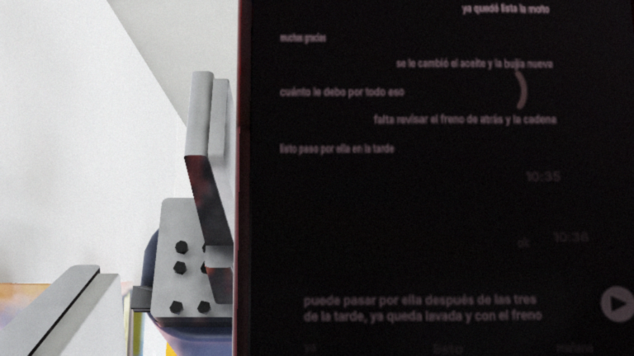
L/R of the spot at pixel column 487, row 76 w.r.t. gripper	Right.
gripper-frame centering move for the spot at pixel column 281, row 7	23 millimetres to the left and 46 millimetres up.
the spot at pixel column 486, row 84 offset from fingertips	16 millimetres to the right, 32 millimetres up and 36 millimetres forward.
